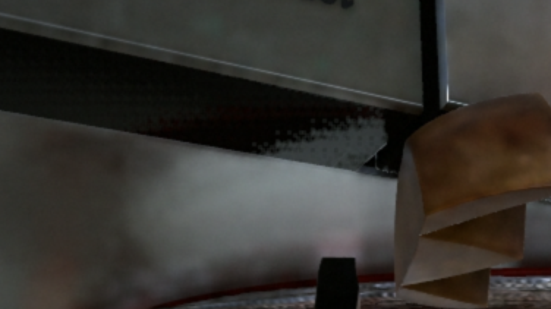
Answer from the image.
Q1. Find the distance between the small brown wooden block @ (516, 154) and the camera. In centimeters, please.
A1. around 13.4 cm

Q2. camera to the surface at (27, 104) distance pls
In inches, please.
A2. around 6.1 in

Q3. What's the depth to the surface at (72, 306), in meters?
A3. around 0.332 m

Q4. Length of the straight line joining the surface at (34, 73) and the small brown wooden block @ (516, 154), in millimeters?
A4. around 84 mm

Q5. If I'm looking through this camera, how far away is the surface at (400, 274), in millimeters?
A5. around 177 mm

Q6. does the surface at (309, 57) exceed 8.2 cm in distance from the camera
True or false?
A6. true

